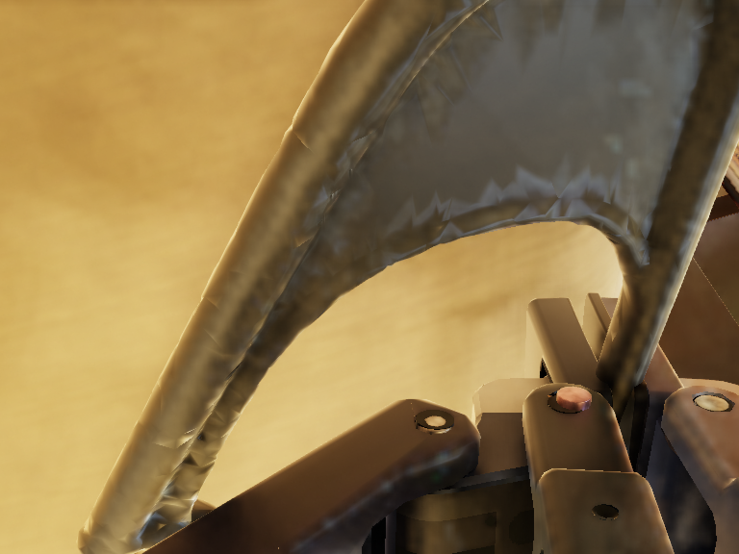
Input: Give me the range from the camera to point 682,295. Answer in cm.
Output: About 45.7 centimetres.
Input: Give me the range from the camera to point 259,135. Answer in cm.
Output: About 13.1 centimetres.
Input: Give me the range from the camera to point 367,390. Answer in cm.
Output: About 17.9 centimetres.
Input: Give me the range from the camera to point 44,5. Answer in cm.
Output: About 10.9 centimetres.
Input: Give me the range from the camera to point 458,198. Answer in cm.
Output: About 9.5 centimetres.
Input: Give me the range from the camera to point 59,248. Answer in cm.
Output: About 13.6 centimetres.
